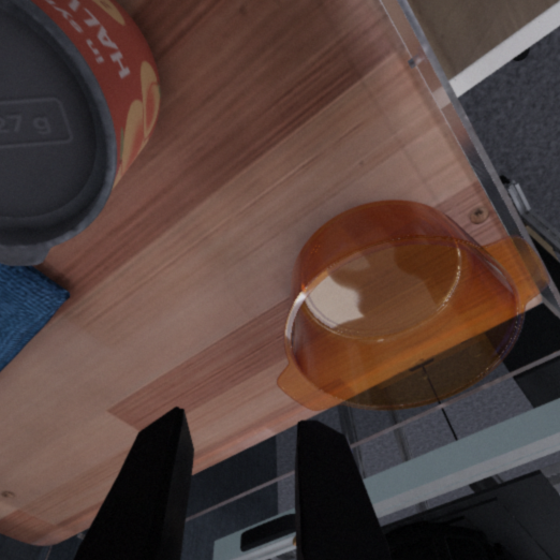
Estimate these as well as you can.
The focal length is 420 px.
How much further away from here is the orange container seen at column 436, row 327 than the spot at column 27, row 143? About 97 mm.
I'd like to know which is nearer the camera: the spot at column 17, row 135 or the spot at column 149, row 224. The spot at column 17, row 135.
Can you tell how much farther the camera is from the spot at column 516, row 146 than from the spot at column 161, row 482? About 676 mm.
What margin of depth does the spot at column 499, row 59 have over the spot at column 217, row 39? About 113 mm.
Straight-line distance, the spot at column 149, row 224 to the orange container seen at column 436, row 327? About 137 mm.
